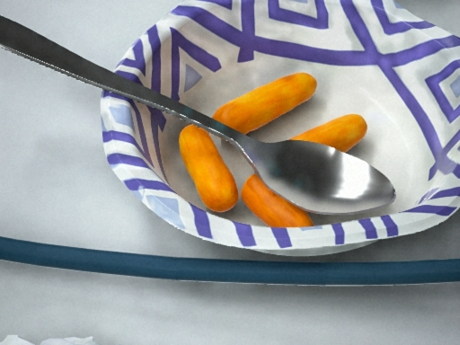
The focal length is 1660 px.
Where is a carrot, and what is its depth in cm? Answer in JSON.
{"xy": [248, 119], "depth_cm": 66.2}
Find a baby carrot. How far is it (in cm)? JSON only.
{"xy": [220, 178], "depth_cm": 63.5}
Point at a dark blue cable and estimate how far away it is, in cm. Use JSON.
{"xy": [384, 269], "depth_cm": 59.1}
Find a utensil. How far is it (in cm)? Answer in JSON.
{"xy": [350, 188], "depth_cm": 63.8}
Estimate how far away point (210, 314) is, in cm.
61.1
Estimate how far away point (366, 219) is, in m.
0.59
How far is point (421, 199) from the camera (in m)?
0.65
